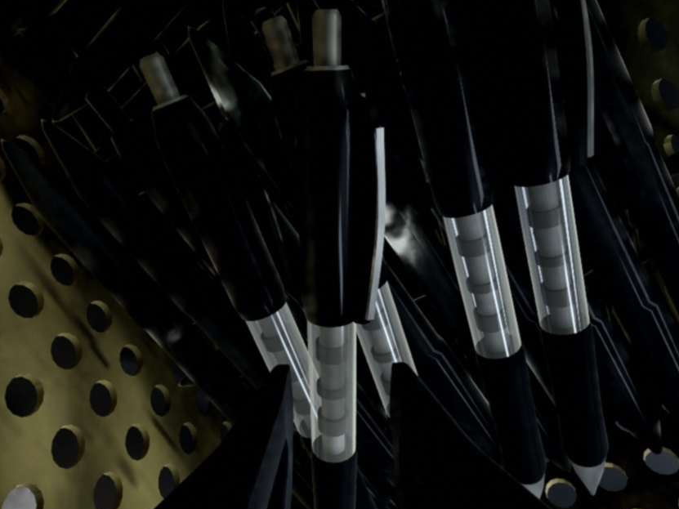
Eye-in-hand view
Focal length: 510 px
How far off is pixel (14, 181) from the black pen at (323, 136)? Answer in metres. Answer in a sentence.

The direct distance between the black pen at (323, 136) and pixel (14, 181) works out to 0.083 metres.

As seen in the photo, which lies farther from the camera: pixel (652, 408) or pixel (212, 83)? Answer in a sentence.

Between pixel (652, 408) and pixel (212, 83), the object deeper in the scene is pixel (652, 408).

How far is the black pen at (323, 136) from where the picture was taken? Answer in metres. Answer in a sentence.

The range from the camera to the black pen at (323, 136) is 0.087 metres.

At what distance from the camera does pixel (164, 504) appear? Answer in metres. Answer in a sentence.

From where the picture was taken, pixel (164, 504) is about 0.061 metres away.

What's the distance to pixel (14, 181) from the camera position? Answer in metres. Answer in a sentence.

The depth of pixel (14, 181) is 0.120 metres.

